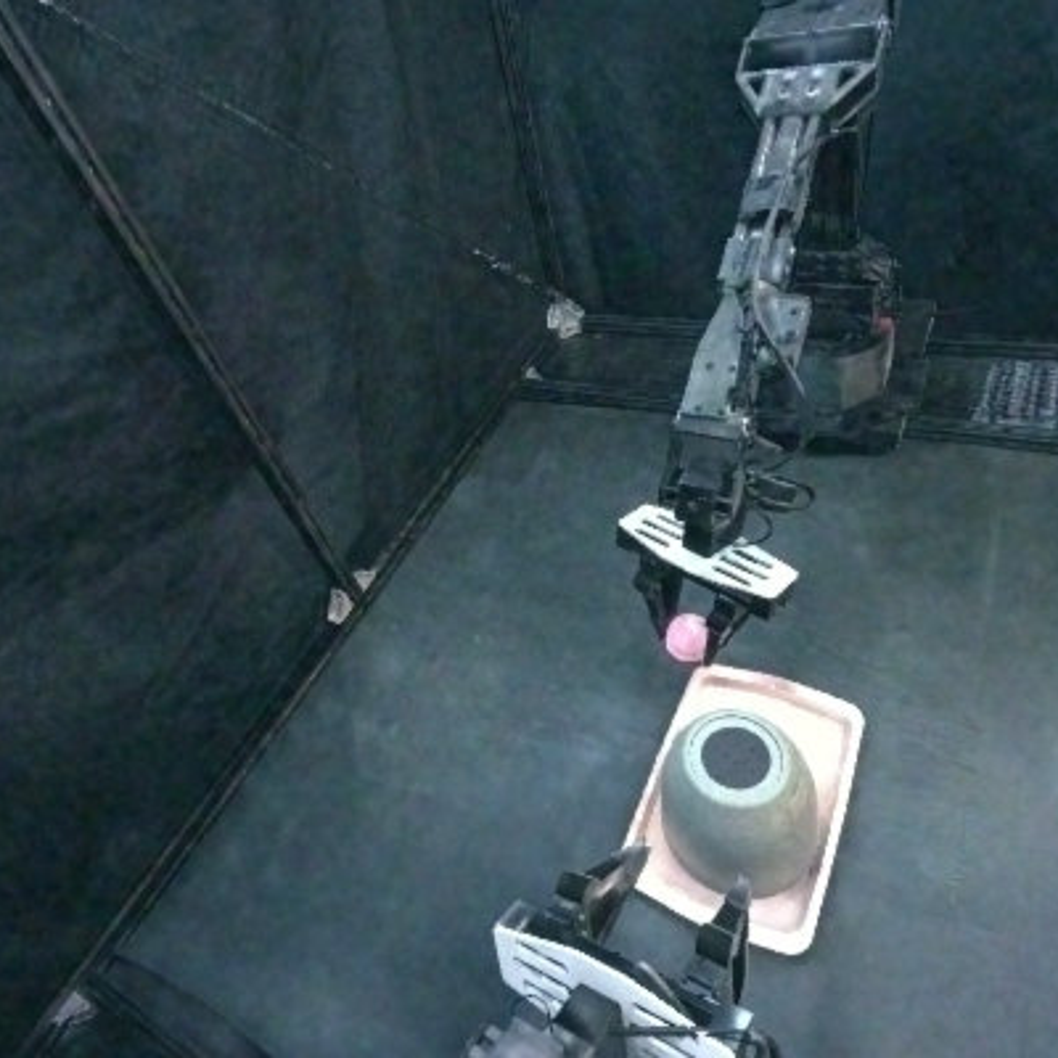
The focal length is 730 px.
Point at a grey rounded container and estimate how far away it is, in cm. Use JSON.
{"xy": [741, 765], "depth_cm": 52.2}
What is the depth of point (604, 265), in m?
1.11
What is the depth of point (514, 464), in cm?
99.1
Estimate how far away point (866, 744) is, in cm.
62.2
